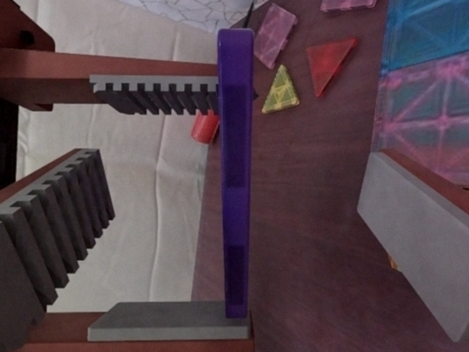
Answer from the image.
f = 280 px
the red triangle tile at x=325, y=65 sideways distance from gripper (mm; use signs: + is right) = 105
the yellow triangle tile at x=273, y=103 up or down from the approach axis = down
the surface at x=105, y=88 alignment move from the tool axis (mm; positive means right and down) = (-33, -24)
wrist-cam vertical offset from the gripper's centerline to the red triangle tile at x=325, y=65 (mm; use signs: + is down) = -12
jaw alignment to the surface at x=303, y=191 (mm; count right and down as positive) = (82, 130)
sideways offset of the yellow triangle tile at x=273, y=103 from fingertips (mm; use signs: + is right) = 53
